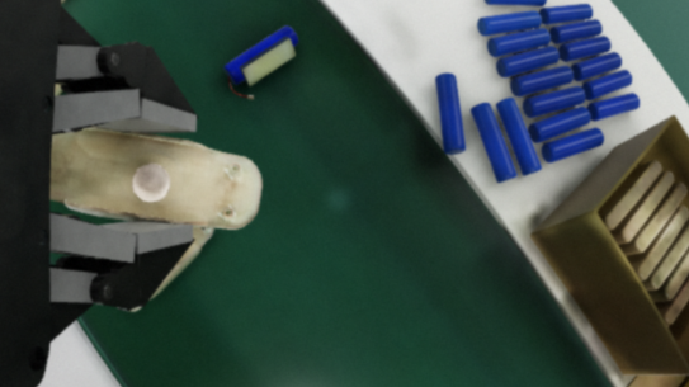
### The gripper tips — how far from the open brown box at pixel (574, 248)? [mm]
303

